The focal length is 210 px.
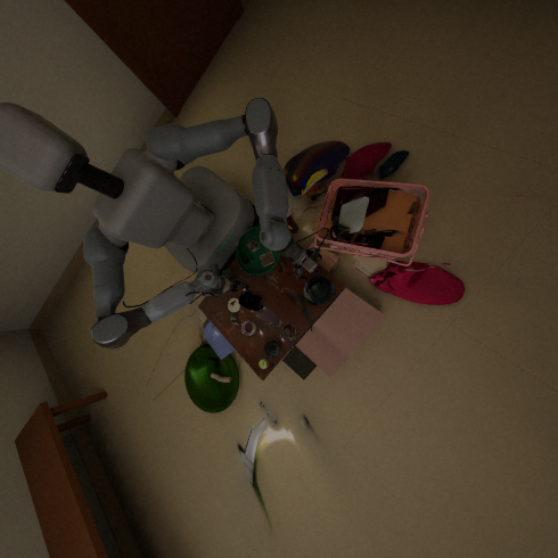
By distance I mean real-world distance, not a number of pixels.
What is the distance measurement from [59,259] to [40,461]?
1541mm

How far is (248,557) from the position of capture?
3.826ft

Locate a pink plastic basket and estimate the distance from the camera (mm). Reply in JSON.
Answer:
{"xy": [419, 191], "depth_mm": 944}

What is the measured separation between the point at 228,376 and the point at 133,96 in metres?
2.149

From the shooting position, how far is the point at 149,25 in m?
1.455

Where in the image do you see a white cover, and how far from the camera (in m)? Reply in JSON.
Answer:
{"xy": [355, 221], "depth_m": 0.976}

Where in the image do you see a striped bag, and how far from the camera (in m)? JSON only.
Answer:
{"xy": [306, 166], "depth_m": 1.229}

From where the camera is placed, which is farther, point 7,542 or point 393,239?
point 7,542

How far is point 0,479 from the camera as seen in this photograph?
1287 mm

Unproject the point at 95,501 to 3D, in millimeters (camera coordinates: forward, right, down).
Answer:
(1467, -1293, 1576)

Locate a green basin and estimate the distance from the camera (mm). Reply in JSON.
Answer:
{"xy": [224, 394], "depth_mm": 1351}

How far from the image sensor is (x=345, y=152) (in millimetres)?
1268

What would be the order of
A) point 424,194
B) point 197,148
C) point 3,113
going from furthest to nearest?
point 424,194
point 197,148
point 3,113

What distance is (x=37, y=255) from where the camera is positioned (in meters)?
1.788

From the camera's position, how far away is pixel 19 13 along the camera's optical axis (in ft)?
3.669

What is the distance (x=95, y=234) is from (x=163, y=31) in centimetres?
174.5

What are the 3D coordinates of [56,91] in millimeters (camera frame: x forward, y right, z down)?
(1351, -1392, -1169)

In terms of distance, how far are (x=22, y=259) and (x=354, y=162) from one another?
103.11 inches

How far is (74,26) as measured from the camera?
126.0 cm

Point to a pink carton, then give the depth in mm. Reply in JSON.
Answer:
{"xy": [338, 330], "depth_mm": 1002}

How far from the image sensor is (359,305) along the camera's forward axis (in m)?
0.987

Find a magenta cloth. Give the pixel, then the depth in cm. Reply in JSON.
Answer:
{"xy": [405, 279], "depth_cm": 106.3}

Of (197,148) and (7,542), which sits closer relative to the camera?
(197,148)
